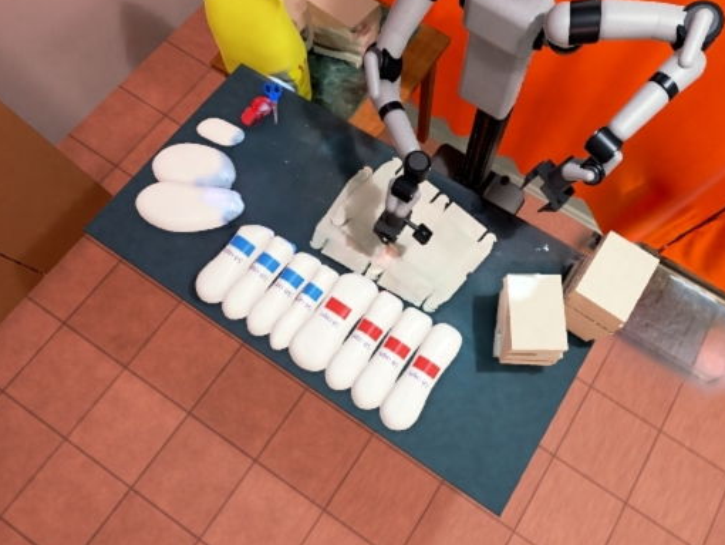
Query: What distance separates the white plastic pack at pixel (x=202, y=161) from the camera? Use meters. Reply in plain English.
Result: I'd say 1.54 m.
Query: What distance separates the surface at (x=339, y=43) from the camera? Use meters. Reply in plain English.
Result: I'd say 1.75 m.
Query: What distance separates the surface at (x=14, y=117) from the camera? Use meters. Reply in plain English.
Result: I'd say 1.87 m.
Query: What distance separates the surface at (x=329, y=150) from the camera? Use meters. Reply in plain English.
Result: I'd say 1.58 m.
Query: What distance separates the surface at (x=371, y=326) from the camera? Use meters. Reply in plain English.
Result: I'd say 1.33 m.
Query: What distance separates the surface at (x=41, y=63) from the camera? Use meters. Reply in plain English.
Result: I'd say 2.36 m.
Query: What's the depth to the surface at (x=515, y=392)? Use meters. Reply in plain English.
Result: It's about 1.31 m away.
